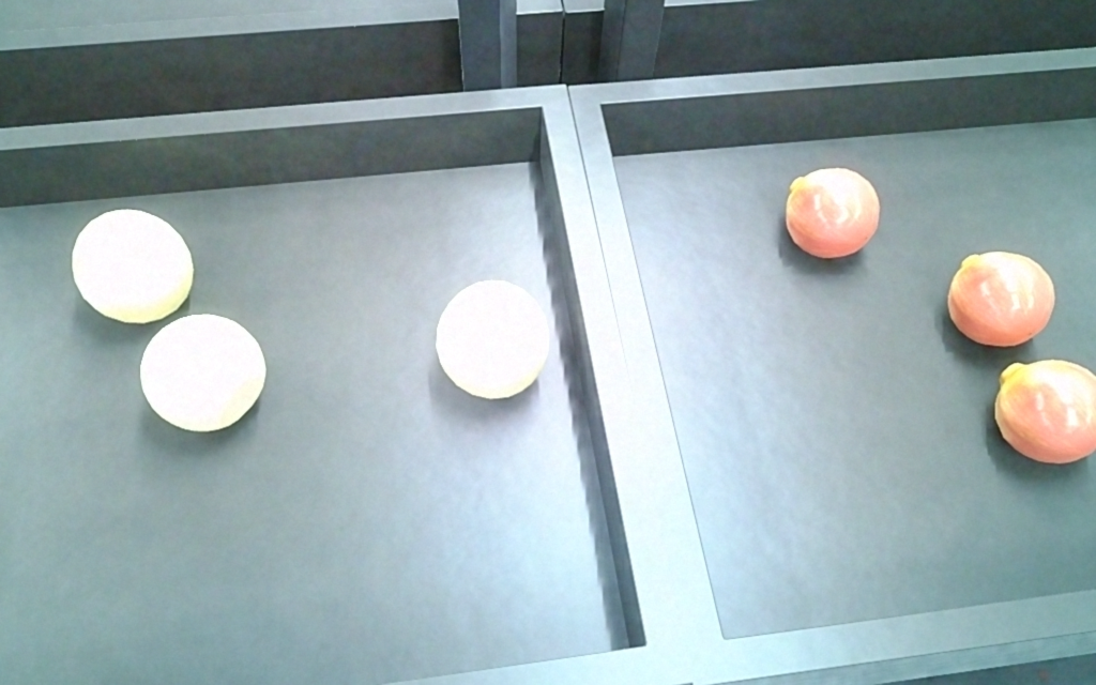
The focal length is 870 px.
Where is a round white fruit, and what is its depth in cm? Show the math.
Location: (493, 320)
Endpoints: (492, 281), (492, 397)
Apparent size = 397 - 281 = 116 px
Real size ~ 8.5 cm
Depth = focal length * real size / apparent size = 870 * 8.5 / 116 = 63.8 cm
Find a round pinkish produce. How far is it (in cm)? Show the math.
Location: (1048, 408)
Endpoints: (1045, 361), (1045, 462)
Apparent size = 462 - 361 = 101 px
Real size ~ 7.3 cm
Depth = focal length * real size / apparent size = 870 * 7.3 / 101 = 62.9 cm
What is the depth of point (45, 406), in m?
0.660
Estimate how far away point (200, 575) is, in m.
0.597
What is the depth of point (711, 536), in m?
0.621
